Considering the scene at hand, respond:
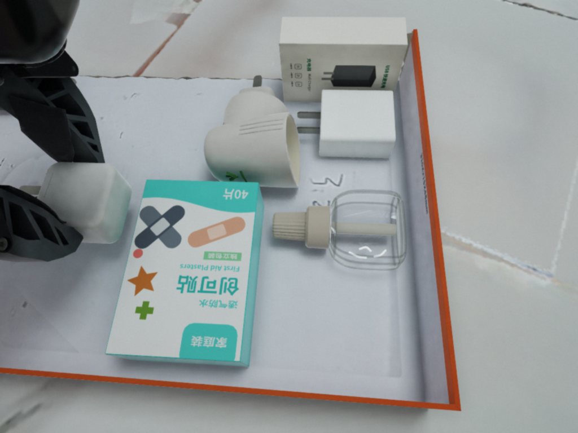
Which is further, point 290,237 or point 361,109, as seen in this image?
point 361,109

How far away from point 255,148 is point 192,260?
0.231 ft

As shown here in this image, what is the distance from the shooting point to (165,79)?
0.306 metres

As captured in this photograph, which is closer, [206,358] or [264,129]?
[206,358]

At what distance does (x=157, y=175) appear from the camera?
270mm

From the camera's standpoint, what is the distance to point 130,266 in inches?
8.25

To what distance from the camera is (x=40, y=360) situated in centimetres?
22.2

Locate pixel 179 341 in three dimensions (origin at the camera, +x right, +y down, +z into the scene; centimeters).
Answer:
(-5.3, 6.1, 19.2)

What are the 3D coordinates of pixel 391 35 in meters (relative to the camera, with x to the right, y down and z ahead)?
(0.062, -0.110, 0.241)

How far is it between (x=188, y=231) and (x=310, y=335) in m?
0.089

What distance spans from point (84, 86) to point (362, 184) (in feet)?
0.744

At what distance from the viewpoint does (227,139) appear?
227 millimetres

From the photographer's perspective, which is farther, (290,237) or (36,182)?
(36,182)

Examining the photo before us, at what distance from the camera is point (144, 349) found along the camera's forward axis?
0.191 m

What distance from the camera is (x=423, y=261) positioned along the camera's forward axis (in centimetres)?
21.6

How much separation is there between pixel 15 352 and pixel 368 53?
0.272m

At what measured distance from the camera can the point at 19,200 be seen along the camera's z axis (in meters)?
0.165
